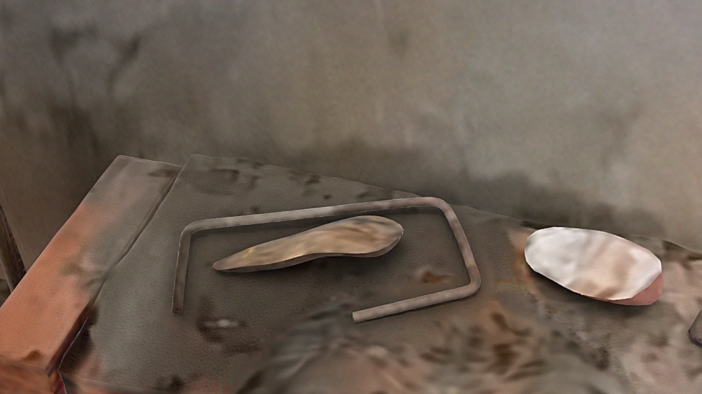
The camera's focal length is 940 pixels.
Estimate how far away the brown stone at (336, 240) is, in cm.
50.4
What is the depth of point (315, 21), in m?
0.477
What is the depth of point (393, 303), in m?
0.471
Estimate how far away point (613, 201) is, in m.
0.504
